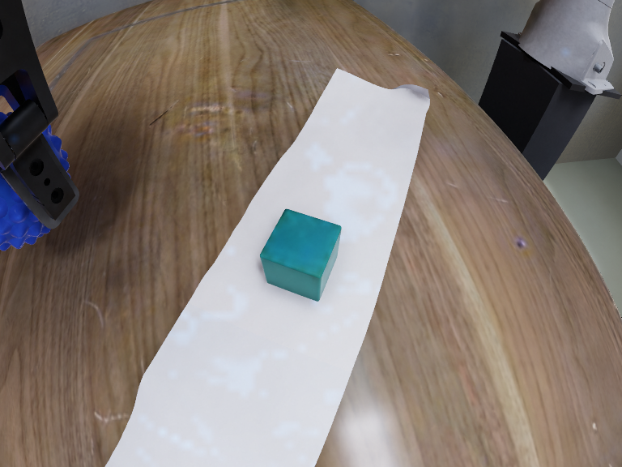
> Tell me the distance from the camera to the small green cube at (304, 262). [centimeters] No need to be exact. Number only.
12
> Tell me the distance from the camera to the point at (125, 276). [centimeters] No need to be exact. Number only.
15
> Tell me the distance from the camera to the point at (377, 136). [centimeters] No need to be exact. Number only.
20
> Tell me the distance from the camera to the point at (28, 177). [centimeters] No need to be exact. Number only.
8
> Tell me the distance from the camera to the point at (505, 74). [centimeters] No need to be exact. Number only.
41
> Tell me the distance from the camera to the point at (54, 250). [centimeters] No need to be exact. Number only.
15
